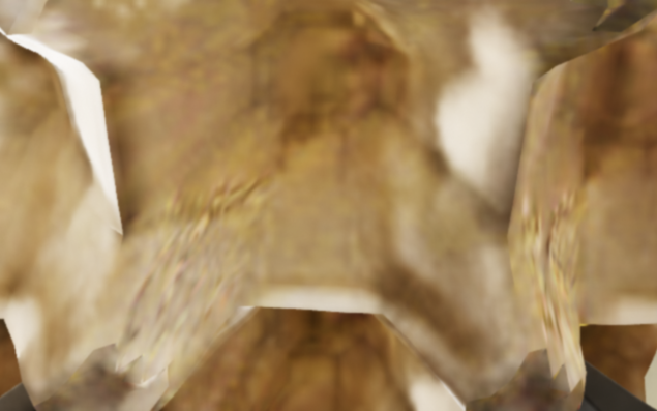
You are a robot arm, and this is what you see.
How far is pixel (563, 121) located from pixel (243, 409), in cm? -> 7.2 centimetres.
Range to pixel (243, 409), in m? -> 0.116 metres.
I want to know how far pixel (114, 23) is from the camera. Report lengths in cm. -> 6.1 centimetres.
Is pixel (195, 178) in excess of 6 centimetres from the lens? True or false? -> True.
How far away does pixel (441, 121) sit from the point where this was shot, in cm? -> 8.6 centimetres.
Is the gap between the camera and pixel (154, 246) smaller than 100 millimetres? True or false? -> True.
